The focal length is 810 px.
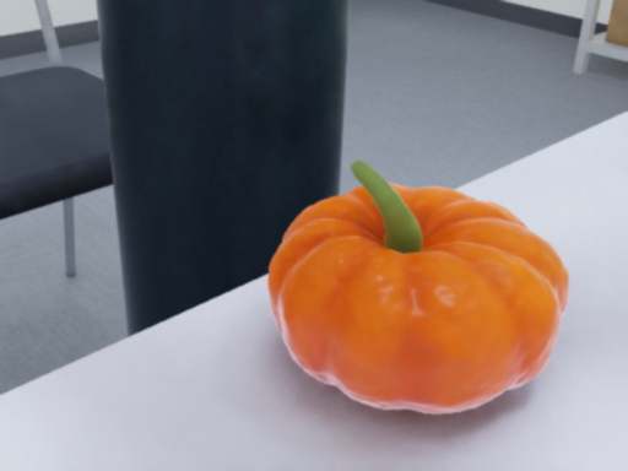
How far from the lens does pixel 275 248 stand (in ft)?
1.655

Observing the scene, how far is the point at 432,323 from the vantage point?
19.7cm

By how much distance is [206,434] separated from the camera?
0.216 meters

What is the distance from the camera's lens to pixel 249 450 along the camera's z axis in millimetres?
211

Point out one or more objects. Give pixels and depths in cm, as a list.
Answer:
- orange pumpkin [345,291]: 20.4 cm

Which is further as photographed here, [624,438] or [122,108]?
[122,108]

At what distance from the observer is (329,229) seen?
21.9 cm

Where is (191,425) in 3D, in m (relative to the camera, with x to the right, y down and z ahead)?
(-0.033, 0.051, 0.219)

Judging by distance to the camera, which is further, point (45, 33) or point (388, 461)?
point (45, 33)

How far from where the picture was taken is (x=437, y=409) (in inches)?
8.13

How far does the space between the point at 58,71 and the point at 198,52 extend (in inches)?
38.89

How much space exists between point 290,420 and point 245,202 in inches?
10.68

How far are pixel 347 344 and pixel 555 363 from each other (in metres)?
0.082

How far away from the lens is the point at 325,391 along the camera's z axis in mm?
233

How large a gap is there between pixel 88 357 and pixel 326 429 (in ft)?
0.252

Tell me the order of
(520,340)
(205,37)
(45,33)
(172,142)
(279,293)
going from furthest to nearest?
(45,33), (172,142), (205,37), (279,293), (520,340)

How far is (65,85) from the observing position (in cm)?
128.1

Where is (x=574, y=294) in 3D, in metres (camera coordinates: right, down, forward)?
(0.091, 0.021, 0.282)
